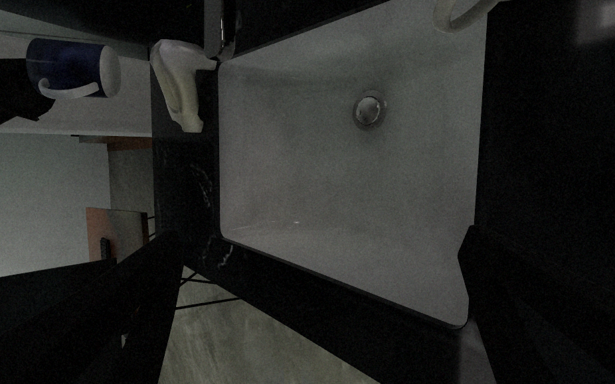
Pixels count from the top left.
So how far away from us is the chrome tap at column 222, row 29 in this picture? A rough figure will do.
31 cm, roughly.
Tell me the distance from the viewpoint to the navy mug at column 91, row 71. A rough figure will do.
Roughly 43 cm.
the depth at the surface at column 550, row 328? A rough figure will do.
24 cm from the camera.
